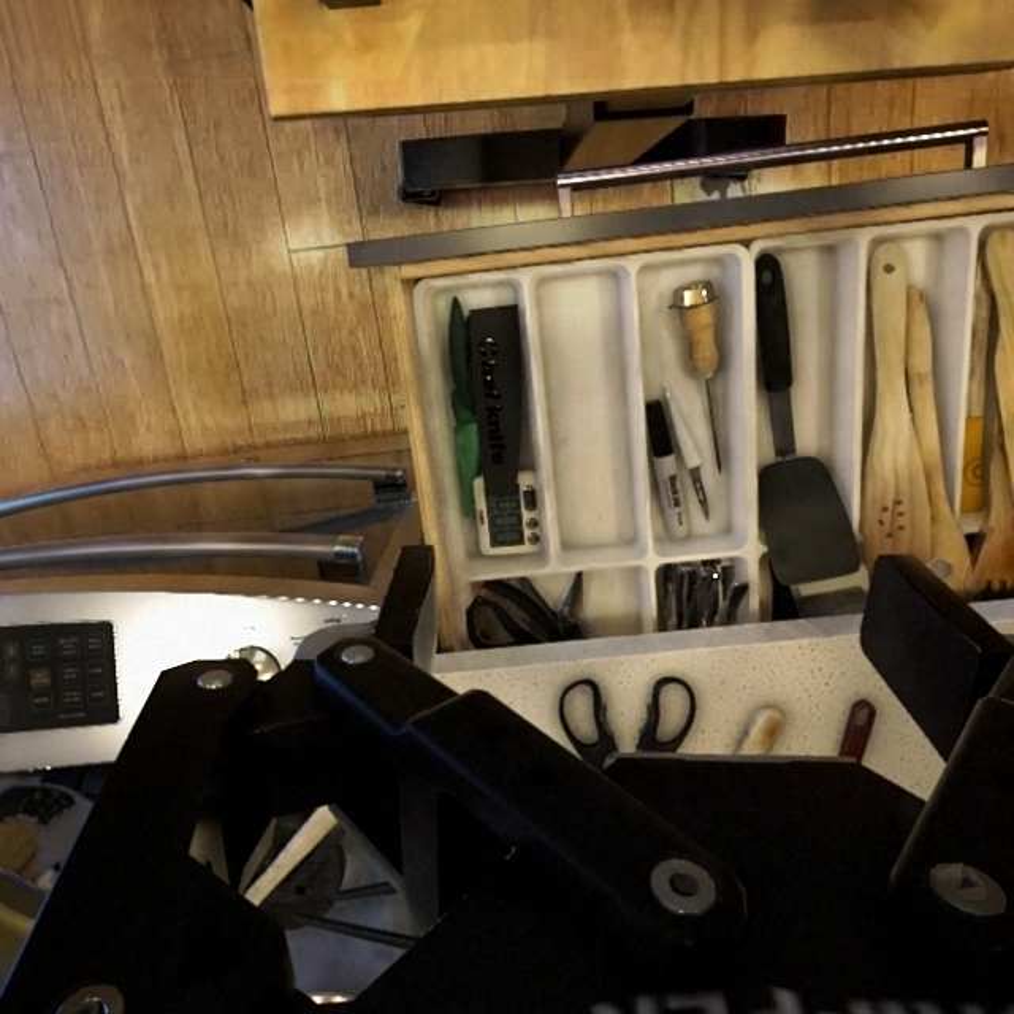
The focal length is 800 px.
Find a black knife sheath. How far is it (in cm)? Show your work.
Pixel: (495, 355)
Edge pixels: (494, 307), (502, 495)
Span in the image = √((502 − 494)² + (495 − 307)²) = 188 px
Actual span ≈ 17.3 cm
Depth = focal length × actual span / span in the image = 800 × 17.3 / 188 = 73.6 cm
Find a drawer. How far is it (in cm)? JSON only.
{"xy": [908, 198], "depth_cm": 60.1}
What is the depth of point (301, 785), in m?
0.11
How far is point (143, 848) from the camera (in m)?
0.08
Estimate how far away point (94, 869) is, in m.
0.08
